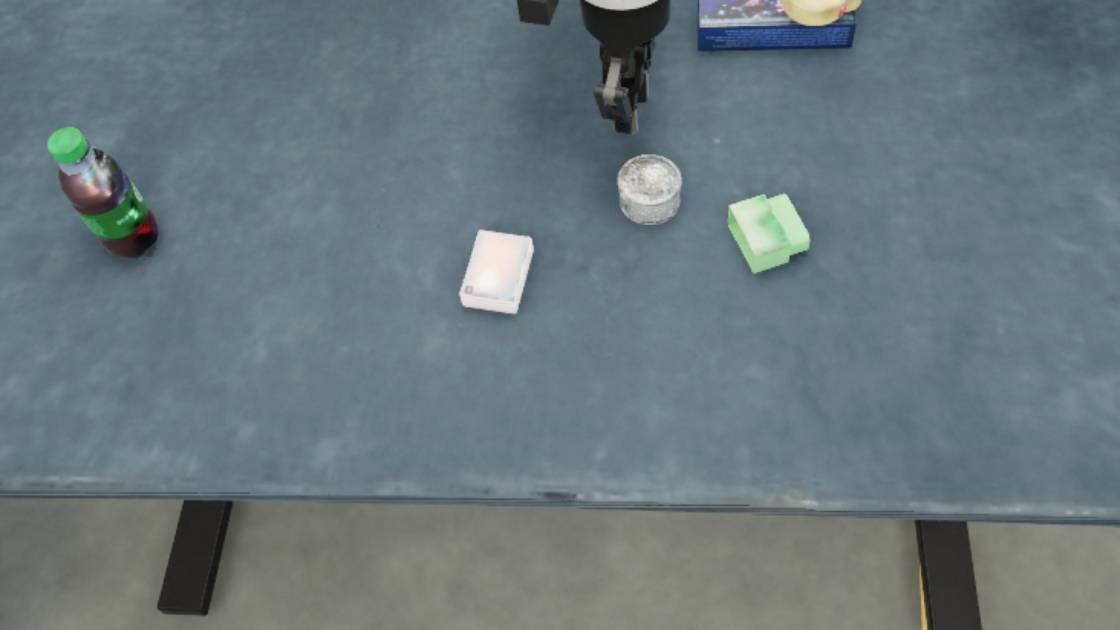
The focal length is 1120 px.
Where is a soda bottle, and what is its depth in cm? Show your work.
Location: (87, 176)
Opposite edges: (81, 218), (132, 183)
Span in pixels = √((132 - 81)² + (218 - 183)²) = 62 px
Real span ≈ 5.6 cm
Depth = focal length · real span / span in pixels = 1120 · 5.6 / 62 = 101.2 cm
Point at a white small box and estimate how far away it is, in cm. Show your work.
Location: (494, 254)
Opposite edges: (486, 310), (506, 234)
Span in pixels = √((506 - 486)² + (310 - 234)²) = 79 px
Real span ≈ 7.6 cm
Depth = focal length · real span / span in pixels = 1120 · 7.6 / 79 = 107.7 cm
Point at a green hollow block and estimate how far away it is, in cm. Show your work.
Location: (773, 243)
Opposite edges: (752, 198), (785, 262)
Span in pixels = √((785 - 752)² + (262 - 198)²) = 72 px
Real span ≈ 6.8 cm
Depth = focal length · real span / span in pixels = 1120 · 6.8 / 72 = 105.8 cm
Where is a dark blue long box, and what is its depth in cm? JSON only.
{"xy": [764, 25], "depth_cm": 116.8}
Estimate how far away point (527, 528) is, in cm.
171.3
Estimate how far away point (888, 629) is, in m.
1.598
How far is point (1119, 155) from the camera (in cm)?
109.5
